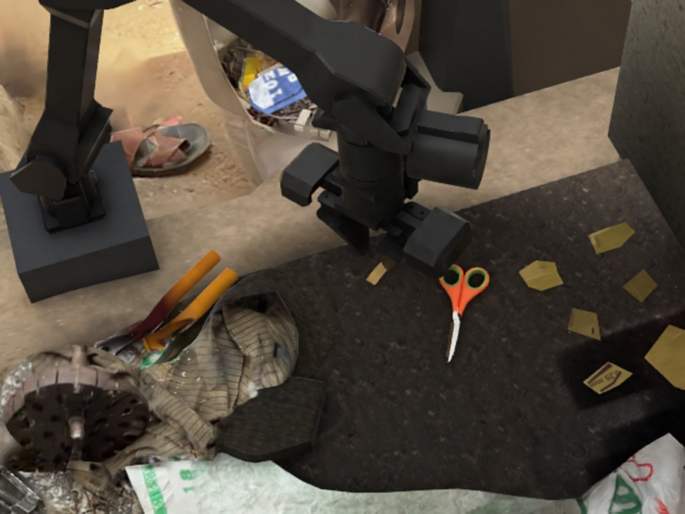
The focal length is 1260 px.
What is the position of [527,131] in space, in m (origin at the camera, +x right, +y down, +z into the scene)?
(0.216, -0.147, 1.478)

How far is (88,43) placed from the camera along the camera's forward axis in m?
1.094

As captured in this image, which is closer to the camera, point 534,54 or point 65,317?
point 65,317

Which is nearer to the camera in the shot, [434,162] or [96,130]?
[434,162]

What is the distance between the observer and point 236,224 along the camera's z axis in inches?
55.58

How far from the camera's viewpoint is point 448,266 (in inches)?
45.20

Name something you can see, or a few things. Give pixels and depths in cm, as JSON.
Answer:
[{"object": "striped cloth", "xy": [252, 350], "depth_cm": 117.6}, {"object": "rotor", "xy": [58, 376], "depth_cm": 112.9}, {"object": "orange scissors", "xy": [470, 290], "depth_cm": 124.3}, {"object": "yellow four-sided scrap", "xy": [583, 324], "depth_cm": 122.0}, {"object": "long yellow tape scrap", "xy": [596, 239], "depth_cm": 127.8}]

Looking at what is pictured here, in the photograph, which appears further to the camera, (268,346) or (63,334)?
(63,334)

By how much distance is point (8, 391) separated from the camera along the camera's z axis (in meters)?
1.117

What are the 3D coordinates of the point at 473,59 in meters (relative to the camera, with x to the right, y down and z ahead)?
(0.158, -0.237, 1.516)

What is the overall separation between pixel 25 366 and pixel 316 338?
0.278 meters

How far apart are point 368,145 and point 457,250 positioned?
0.462ft

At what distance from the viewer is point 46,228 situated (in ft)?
4.322

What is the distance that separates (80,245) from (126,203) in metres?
0.068

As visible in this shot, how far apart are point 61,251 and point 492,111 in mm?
536

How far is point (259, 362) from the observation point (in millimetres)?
1178

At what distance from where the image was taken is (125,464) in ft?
3.738

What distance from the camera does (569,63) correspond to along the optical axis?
5.445ft
